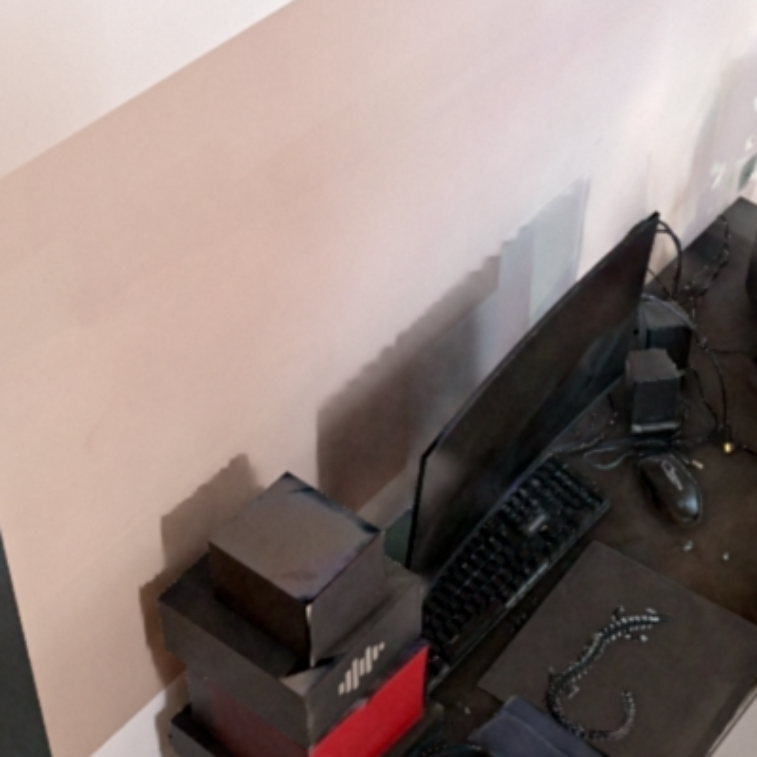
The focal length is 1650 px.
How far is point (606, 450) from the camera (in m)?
2.37
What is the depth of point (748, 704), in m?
2.92
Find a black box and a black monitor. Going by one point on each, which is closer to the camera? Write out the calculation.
Black box: at (310, 573), depth ≈ 169.9 cm
Black monitor: at (499, 450), depth ≈ 205.6 cm
Comparison: 169.9 < 205.6
Closer: black box
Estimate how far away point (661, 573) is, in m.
2.19
